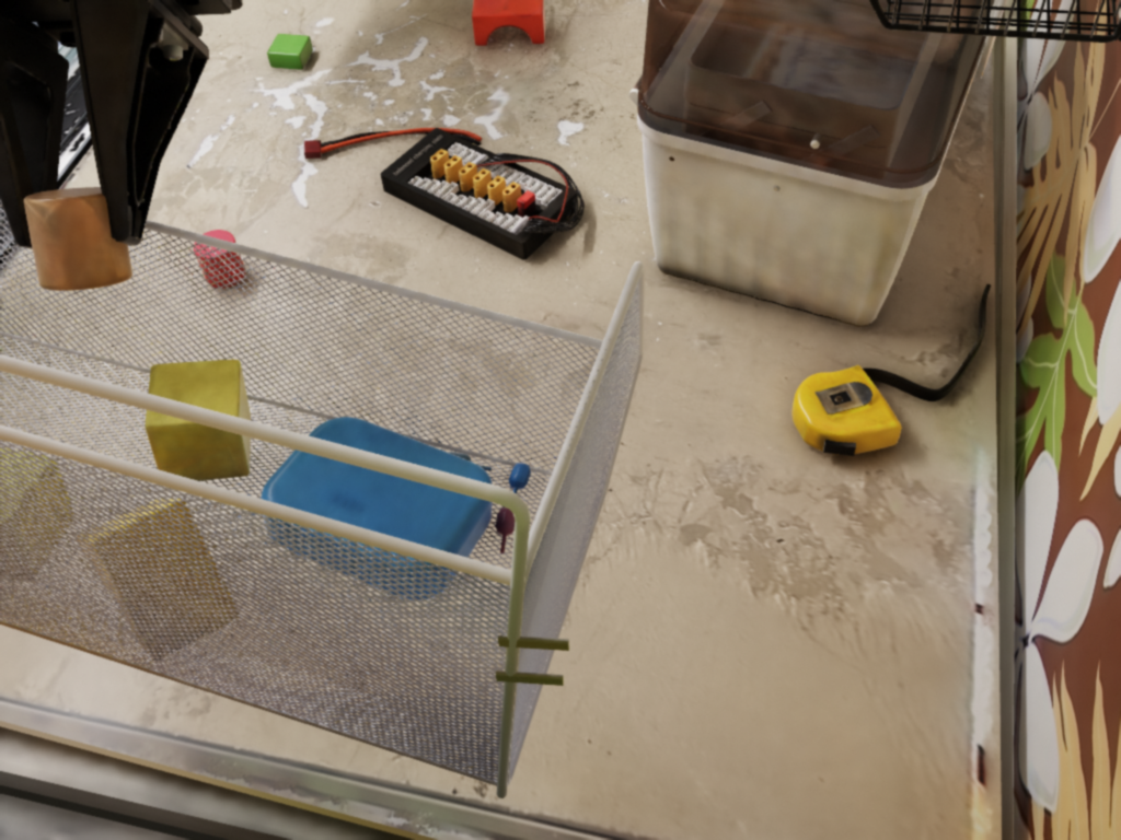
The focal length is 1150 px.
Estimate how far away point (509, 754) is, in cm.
31.0
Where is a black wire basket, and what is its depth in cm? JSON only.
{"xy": [877, 8], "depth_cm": 52.7}
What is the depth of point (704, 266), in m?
0.788
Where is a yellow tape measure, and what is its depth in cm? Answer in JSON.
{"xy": [835, 407], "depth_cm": 70.5}
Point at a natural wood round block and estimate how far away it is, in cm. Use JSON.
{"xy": [69, 230], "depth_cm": 36.6}
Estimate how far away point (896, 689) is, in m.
0.616
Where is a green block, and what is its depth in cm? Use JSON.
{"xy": [300, 50], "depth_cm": 97.5}
